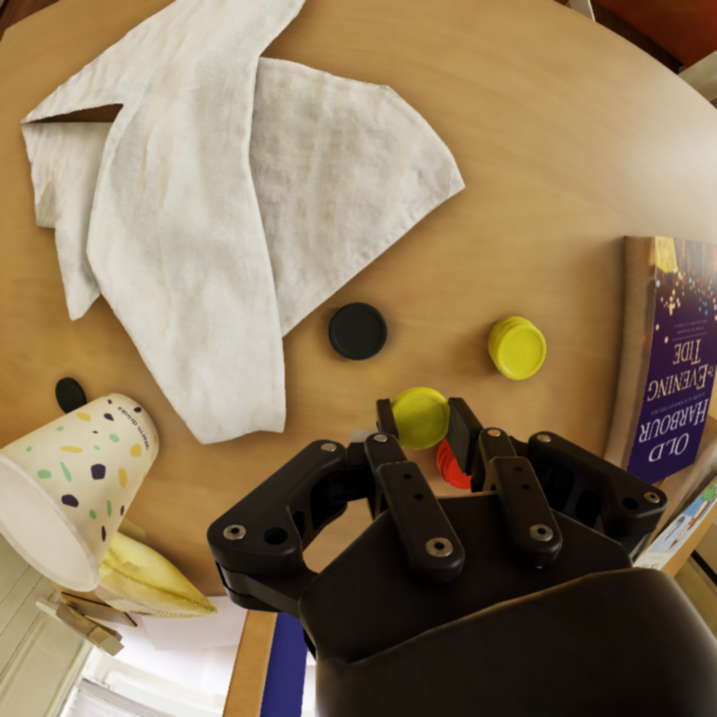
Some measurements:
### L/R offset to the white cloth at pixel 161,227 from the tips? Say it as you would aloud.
Left thirteen centimetres.

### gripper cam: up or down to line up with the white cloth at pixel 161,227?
Up.

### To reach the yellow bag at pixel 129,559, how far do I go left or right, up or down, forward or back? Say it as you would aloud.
Left twenty-two centimetres, down fifteen centimetres, forward one centimetre.

